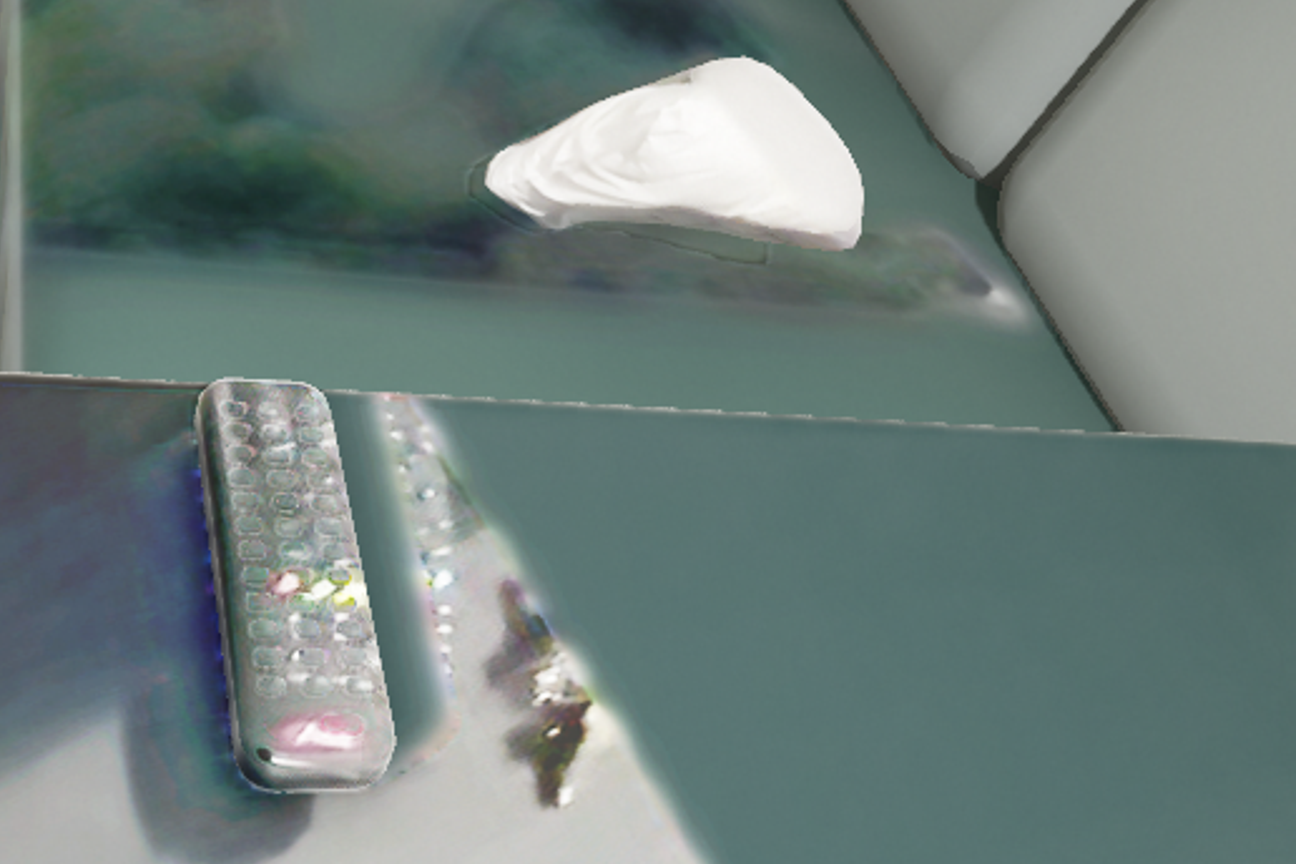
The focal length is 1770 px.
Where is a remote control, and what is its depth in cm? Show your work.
Position in the image: (277, 634)
Edge pixels: (216, 594), (364, 575)
Size in the image = √((364 - 216)² + (594 - 575)²) = 149 px
Physical size ≈ 4.6 cm
Depth = focal length × physical size / size in the image = 1770 × 4.6 / 149 = 54.6 cm
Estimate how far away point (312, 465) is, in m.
0.587
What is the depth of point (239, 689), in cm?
51.3
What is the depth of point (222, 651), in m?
0.536
